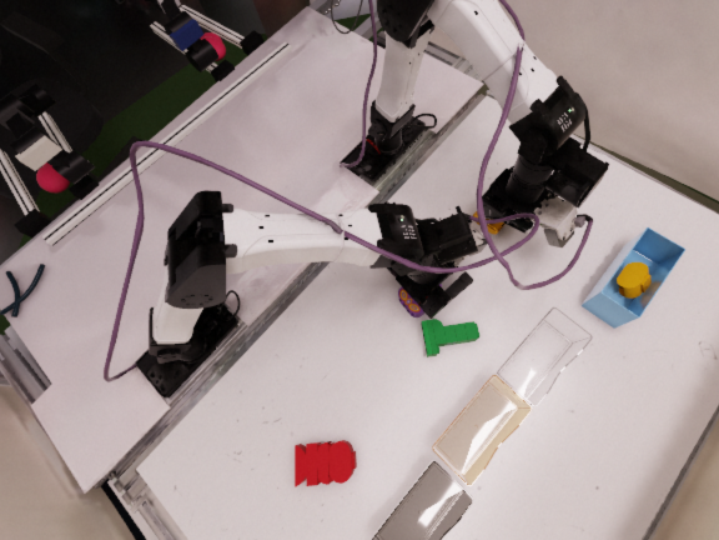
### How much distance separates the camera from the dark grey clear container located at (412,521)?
~60.8cm.

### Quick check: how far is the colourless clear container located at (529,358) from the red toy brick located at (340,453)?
~38.1cm.

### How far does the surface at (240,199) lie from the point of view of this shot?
~88.5cm.

